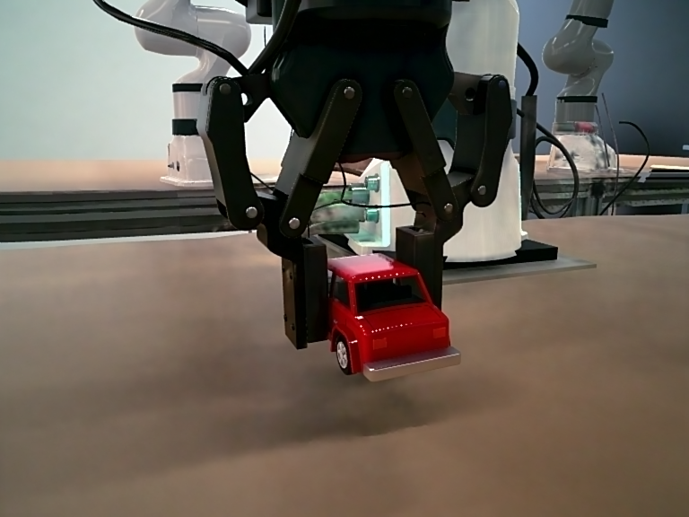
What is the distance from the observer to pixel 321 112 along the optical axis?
24.2 centimetres

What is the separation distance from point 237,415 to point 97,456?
0.059m

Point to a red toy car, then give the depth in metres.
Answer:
(380, 311), 0.249 metres

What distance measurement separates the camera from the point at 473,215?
514 mm

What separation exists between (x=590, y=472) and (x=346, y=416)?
100 mm

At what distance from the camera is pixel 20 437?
0.242 m

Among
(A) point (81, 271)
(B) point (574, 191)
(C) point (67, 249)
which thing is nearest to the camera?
(A) point (81, 271)

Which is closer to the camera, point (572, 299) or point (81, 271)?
point (572, 299)

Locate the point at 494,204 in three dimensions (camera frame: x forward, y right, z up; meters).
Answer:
(0.522, 0.133, 0.048)

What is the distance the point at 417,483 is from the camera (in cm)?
21.2

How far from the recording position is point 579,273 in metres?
0.527

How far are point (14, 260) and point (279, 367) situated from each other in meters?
0.381

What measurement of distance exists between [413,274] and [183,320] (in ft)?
0.629

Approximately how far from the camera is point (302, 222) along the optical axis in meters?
0.247

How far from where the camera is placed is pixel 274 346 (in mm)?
344

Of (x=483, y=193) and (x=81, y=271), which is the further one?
(x=81, y=271)

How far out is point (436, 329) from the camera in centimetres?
24.4

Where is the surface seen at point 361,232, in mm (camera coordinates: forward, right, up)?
(606, 18, 26)
